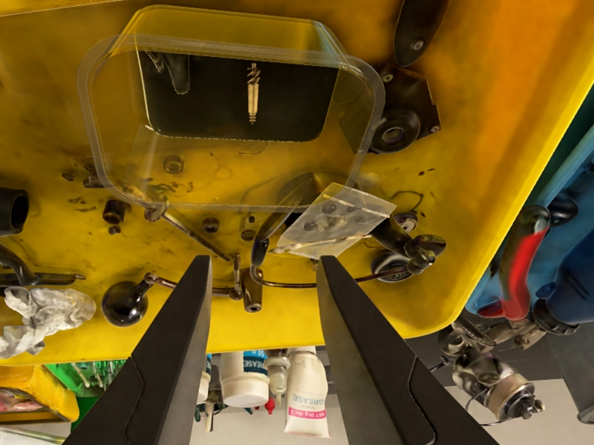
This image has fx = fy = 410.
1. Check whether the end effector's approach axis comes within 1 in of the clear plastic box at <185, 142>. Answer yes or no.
No.
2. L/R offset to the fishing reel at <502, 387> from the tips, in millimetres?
The TCP must translate sideways to align with the fishing reel at <502, 387>, by 205 mm right.
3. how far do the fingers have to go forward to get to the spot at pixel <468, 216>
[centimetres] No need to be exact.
Moving straight along its axis, the tool tip reaches the level of the spot at pixel <468, 216> after 8 cm.
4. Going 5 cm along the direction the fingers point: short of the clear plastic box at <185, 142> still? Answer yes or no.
Yes.
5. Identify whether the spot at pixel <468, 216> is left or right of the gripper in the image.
Relative to the gripper, the spot at pixel <468, 216> is on the right.
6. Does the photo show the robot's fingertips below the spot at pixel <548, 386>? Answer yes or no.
No.
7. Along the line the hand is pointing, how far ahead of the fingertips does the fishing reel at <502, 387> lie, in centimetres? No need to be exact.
Along the tool axis, the fishing reel at <502, 387> sits beyond the tool tip by 6 cm.
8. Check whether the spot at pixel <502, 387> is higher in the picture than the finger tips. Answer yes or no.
No.
